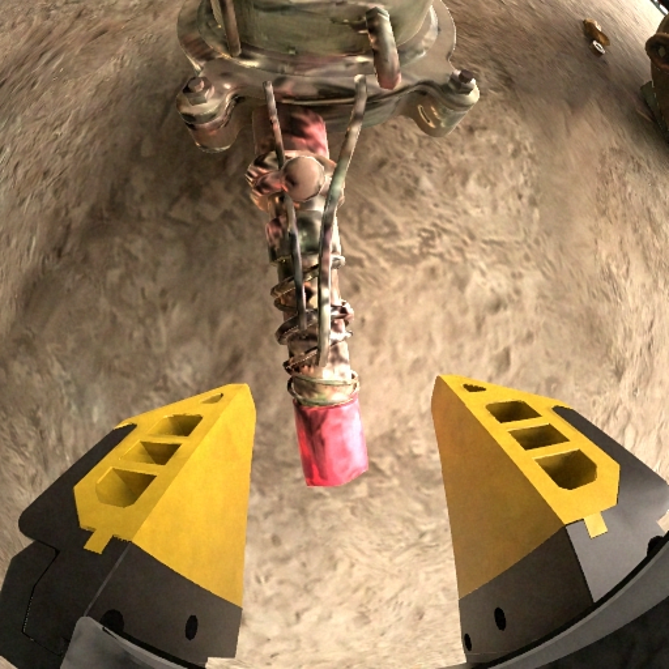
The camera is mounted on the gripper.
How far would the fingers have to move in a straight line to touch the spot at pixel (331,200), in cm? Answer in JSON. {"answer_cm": 7.3}
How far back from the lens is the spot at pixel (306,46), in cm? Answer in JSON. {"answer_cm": 10.1}
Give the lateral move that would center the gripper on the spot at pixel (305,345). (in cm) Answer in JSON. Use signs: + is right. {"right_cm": -1.4}
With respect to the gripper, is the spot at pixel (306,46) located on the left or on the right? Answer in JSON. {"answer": "left"}
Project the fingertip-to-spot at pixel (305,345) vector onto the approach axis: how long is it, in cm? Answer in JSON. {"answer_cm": 3.8}
